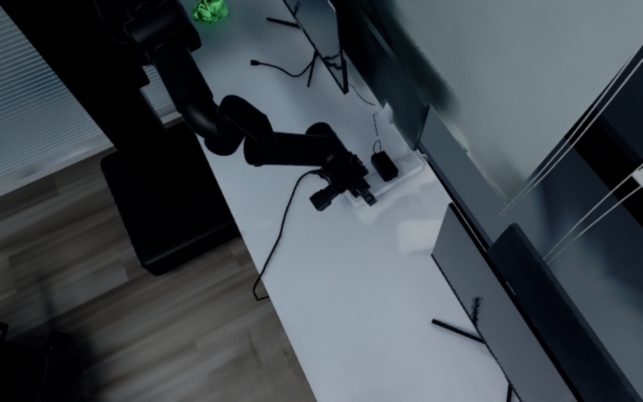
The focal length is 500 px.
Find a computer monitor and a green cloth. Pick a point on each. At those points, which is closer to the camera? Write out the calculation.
Computer monitor: pixel (325, 18), depth: about 132.9 cm
Green cloth: pixel (207, 11), depth: about 173.8 cm
Compare the depths: 132.9 < 173.8
Closer to the camera: computer monitor
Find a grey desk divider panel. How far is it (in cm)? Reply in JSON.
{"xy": [382, 82], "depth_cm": 153.1}
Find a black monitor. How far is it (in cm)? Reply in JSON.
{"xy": [488, 290], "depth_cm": 99.8}
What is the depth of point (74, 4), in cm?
115.3
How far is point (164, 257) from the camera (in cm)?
199.5
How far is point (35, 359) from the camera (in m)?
1.668
